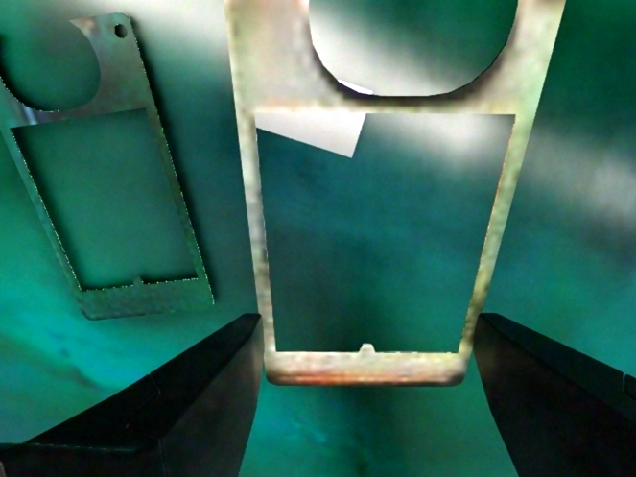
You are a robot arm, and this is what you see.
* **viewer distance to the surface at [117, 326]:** 17.8 cm
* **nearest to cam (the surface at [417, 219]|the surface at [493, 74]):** The surface at [493, 74]
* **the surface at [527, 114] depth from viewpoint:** 7.7 cm
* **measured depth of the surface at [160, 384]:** 7.0 cm
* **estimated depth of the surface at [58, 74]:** 13.9 cm
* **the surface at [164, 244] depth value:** 16.2 cm
